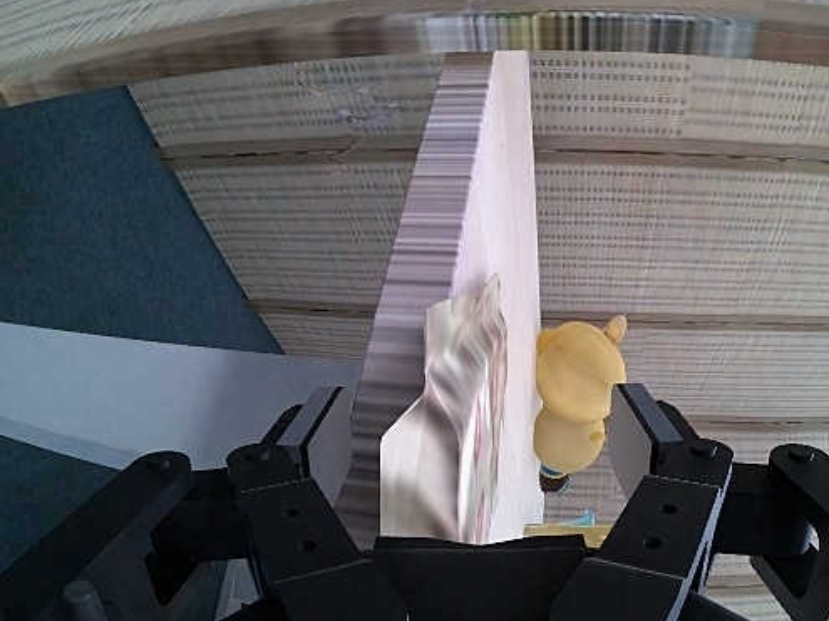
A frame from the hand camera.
- Compared with the jaws, is point column 499, row 82 on the left or the right? Use a full sentence.
- Aligning the TCP with point column 499, row 82 requires a shift to the right.
- Looking at this photo, what's the depth of point column 499, row 82? Use a full sentence.
- In this image, the depth of point column 499, row 82 is roughly 31 centimetres.
- How far forward is point column 489, row 295, measured from the fingertips along where the gripper points? Use a full sentence.
- The approach-axis offset between the TCP and point column 489, row 295 is 10 centimetres.
